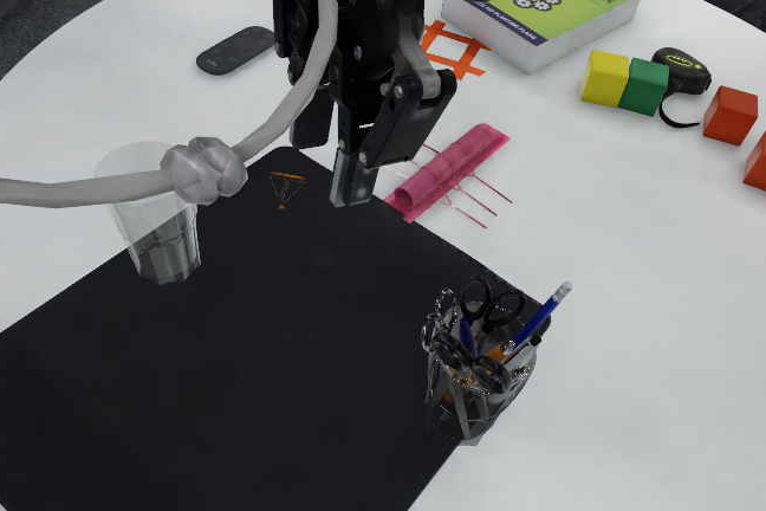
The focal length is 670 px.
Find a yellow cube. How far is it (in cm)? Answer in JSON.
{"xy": [599, 71], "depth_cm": 85.9}
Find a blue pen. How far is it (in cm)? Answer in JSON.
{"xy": [537, 322], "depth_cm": 48.2}
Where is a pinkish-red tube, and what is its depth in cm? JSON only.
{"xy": [415, 200], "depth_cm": 71.9}
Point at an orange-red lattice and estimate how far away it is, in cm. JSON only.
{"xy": [426, 41], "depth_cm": 94.8}
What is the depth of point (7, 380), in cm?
55.6
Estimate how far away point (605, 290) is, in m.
0.69
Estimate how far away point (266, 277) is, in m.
0.65
